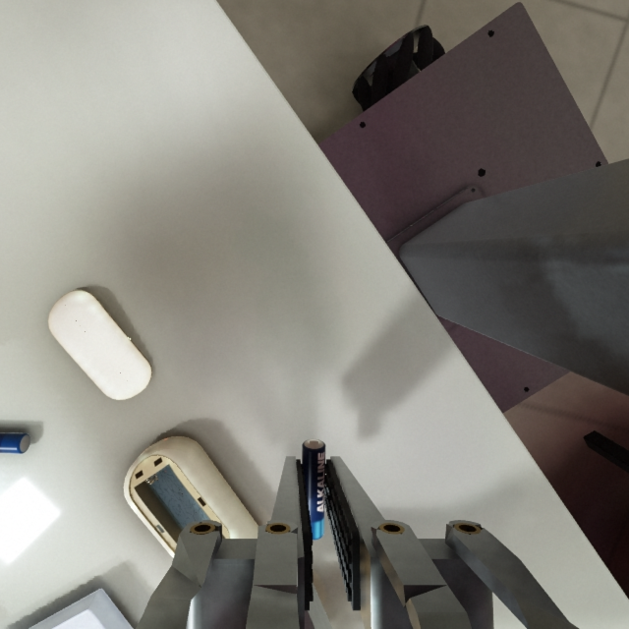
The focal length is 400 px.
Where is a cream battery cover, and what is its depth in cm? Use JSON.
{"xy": [116, 352], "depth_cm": 20.4}
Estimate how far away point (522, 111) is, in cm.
62.8
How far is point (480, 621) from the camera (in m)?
0.09
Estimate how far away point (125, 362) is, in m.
0.21
